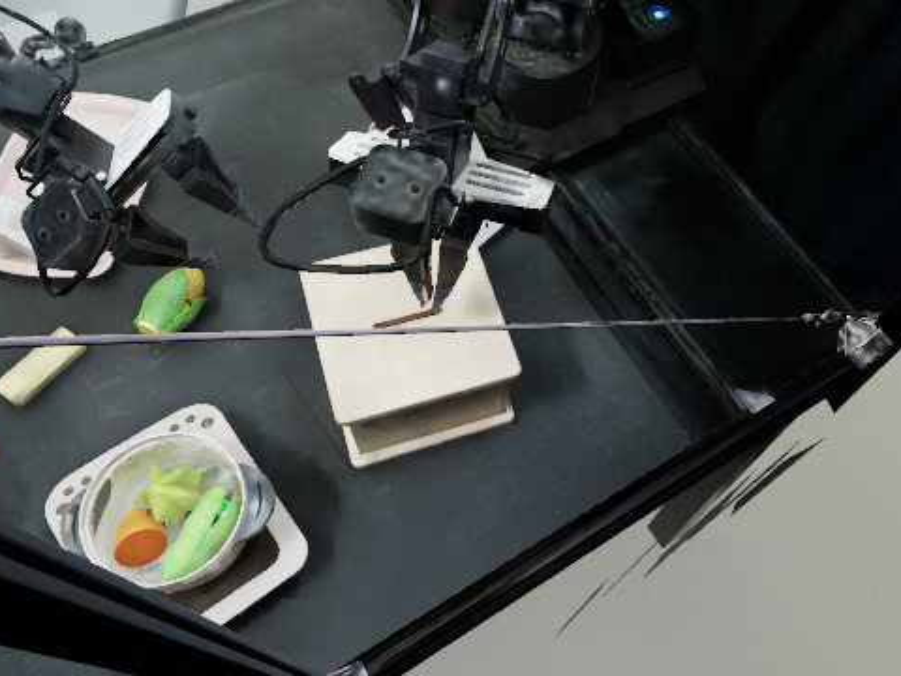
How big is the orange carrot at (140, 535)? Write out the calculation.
Real size ≈ 4.6 cm
Endpoints: (140, 507), (140, 566)
Apparent size = 566 − 507 = 59 px
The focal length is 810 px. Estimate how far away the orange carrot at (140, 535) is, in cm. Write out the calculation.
Depth = focal length × real size ÷ apparent size = 810 × 4.6 ÷ 59 = 63.2 cm
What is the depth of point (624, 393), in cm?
77.3
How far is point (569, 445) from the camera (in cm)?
74.5
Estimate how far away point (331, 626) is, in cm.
65.7
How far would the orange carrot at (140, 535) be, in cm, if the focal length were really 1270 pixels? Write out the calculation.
Depth = focal length × real size ÷ apparent size = 1270 × 4.6 ÷ 59 = 99.0 cm
